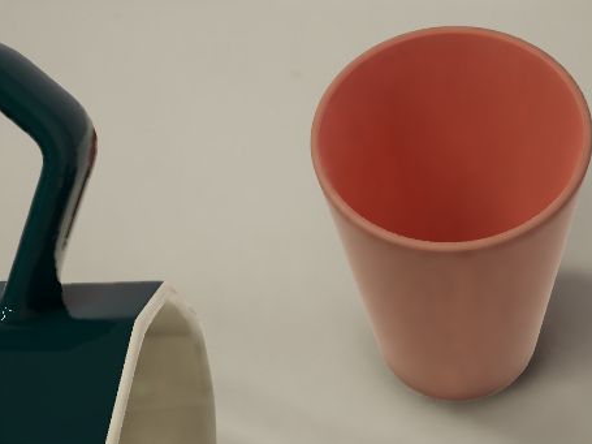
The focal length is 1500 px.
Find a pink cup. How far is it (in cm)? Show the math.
Position in the image: (500, 163)
Endpoints: (315, 170), (565, 244)
Size in the image = √((565 - 315)² + (244 - 170)²) = 261 px
Physical size ≈ 8.4 cm
Depth = focal length × physical size / size in the image = 1500 × 8.4 / 261 = 48.3 cm
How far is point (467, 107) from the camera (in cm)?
52.0
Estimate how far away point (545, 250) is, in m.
0.47
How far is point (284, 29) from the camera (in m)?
0.67
